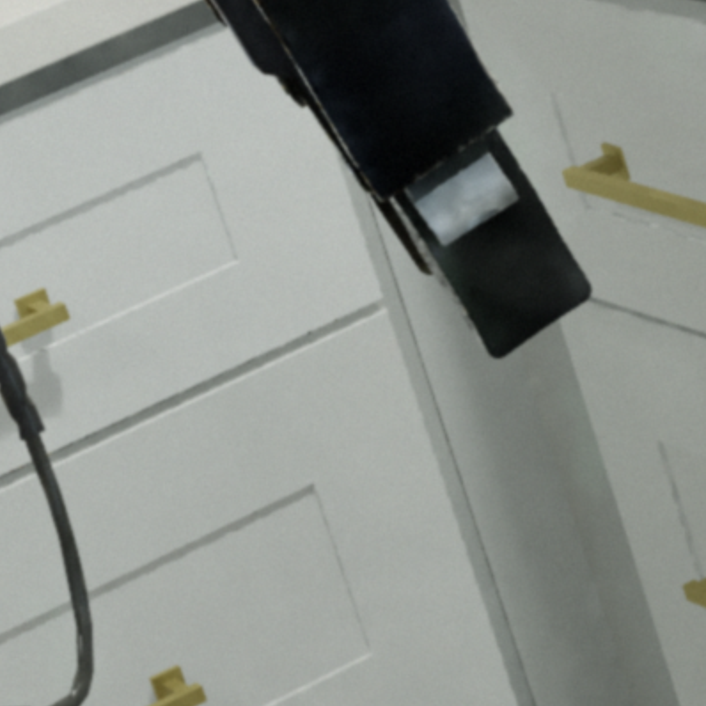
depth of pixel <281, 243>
2.24 m
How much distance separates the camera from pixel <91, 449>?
2.21 m
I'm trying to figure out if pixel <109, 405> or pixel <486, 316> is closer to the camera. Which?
Pixel <486, 316>
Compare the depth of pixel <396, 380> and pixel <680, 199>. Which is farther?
Pixel <396, 380>
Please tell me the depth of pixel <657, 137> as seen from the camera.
2.02 m
